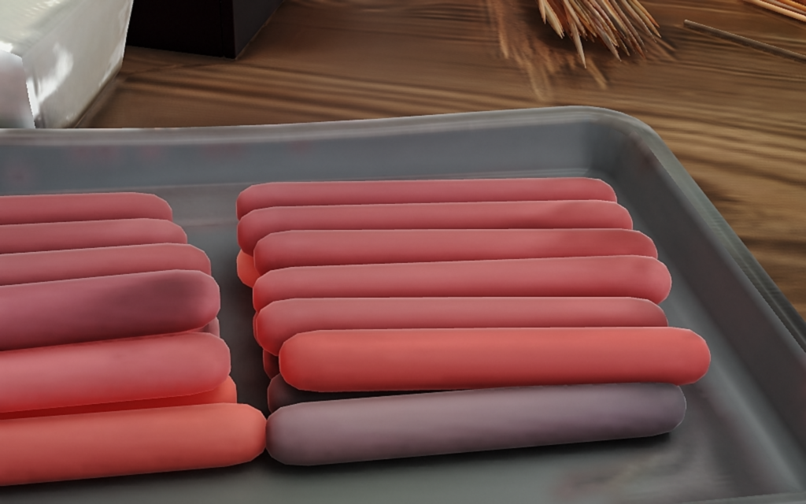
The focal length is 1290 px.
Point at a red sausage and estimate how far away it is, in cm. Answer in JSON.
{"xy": [27, 324], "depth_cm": 28.9}
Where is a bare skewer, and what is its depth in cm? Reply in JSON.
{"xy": [768, 46], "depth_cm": 55.7}
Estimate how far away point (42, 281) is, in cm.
30.2
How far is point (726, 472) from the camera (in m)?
0.315
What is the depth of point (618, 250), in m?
0.356
